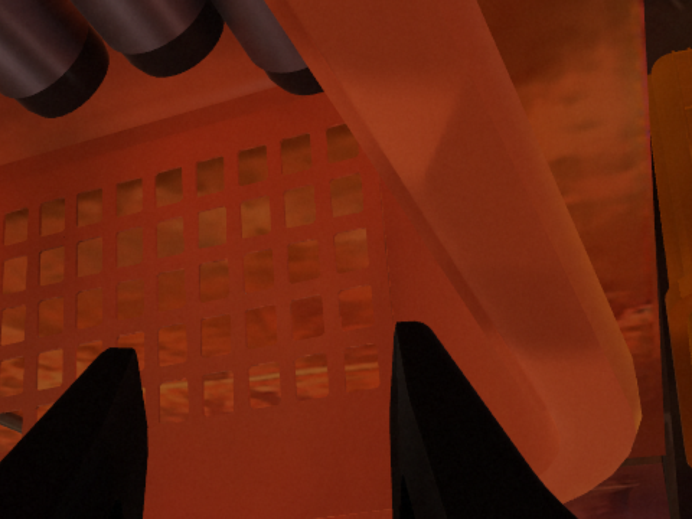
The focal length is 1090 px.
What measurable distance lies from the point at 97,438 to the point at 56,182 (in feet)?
0.57

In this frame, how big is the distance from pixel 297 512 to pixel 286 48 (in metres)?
0.09

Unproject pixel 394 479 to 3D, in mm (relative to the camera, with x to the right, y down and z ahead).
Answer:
(5, 22, 107)

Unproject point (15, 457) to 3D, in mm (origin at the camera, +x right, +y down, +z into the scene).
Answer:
(-26, 15, 84)

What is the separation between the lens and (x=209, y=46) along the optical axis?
0.653 ft

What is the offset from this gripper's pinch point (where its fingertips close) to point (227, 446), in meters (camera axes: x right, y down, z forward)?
(-0.015, 0.025, 0.103)

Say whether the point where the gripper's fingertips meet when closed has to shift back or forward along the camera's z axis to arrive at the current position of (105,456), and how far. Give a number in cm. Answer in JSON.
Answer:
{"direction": "back", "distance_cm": 1.9}

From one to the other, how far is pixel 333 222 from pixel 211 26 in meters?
0.05

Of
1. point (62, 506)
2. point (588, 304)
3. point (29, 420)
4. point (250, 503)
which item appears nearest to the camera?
point (62, 506)

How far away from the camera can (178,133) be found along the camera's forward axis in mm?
244

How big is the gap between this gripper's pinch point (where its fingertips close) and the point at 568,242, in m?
0.04

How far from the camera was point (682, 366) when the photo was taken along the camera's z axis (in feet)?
3.50

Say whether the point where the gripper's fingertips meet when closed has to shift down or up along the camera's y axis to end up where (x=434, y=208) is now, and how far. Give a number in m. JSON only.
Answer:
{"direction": "up", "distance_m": 0.018}

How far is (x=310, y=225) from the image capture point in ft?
0.73

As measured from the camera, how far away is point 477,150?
10.3cm

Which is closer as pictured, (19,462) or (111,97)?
(19,462)

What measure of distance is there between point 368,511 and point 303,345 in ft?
0.12

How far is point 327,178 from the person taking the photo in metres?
0.22

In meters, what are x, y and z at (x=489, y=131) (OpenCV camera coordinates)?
(0.013, -0.012, 0.102)

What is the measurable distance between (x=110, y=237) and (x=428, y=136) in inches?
6.00

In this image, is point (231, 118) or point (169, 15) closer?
point (169, 15)

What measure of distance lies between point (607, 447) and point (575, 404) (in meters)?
0.02

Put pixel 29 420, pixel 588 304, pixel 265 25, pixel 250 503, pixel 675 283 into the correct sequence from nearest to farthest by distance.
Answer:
pixel 588 304 < pixel 265 25 < pixel 250 503 < pixel 29 420 < pixel 675 283

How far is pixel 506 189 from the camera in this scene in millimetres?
109

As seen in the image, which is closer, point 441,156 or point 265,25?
point 441,156

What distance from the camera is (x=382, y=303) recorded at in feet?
0.69

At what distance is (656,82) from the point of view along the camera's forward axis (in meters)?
1.14
